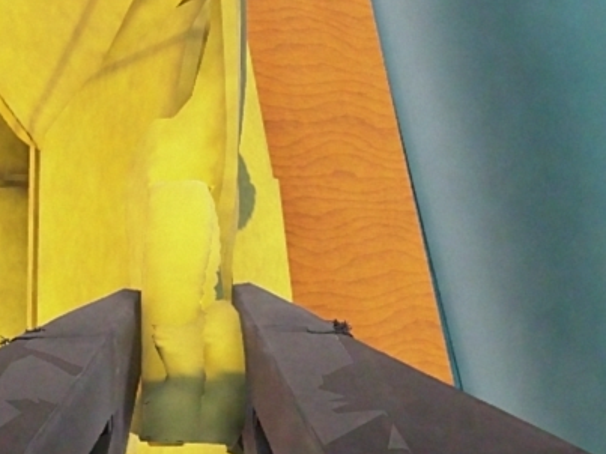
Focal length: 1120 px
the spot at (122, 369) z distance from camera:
14.6 cm.
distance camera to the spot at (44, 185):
21.1 cm.
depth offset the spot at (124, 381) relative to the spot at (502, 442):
4.9 cm.
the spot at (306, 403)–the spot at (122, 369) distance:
4.4 cm.
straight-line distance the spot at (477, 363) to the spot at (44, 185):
43.3 cm.
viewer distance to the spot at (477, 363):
61.2 cm.
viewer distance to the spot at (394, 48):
62.8 cm.
